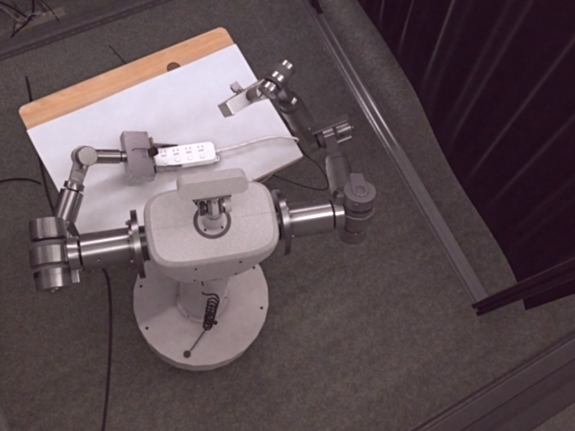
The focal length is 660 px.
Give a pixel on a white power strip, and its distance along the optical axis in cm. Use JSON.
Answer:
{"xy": [199, 155], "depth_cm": 222.5}

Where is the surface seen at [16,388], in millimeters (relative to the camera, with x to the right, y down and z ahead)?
(-1054, 672, 2552)

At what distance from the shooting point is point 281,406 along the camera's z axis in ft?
8.790

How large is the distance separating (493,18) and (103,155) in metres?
1.451

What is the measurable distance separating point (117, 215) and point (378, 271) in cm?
125.5

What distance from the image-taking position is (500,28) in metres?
2.314

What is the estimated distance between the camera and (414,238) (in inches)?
118.09

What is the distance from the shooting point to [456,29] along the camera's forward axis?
256.9cm

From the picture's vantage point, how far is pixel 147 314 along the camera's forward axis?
243.7 centimetres

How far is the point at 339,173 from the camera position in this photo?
1.917m

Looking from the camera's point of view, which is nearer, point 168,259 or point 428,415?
point 168,259

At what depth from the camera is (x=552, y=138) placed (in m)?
2.303

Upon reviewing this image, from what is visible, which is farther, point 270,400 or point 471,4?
point 270,400

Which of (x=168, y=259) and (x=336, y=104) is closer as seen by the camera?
(x=168, y=259)

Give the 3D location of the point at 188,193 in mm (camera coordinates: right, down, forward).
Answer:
(-216, -48, 1432)

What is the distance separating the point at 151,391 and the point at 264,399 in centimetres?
45.5

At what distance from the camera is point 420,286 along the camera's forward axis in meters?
2.931

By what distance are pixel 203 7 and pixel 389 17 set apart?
0.904m
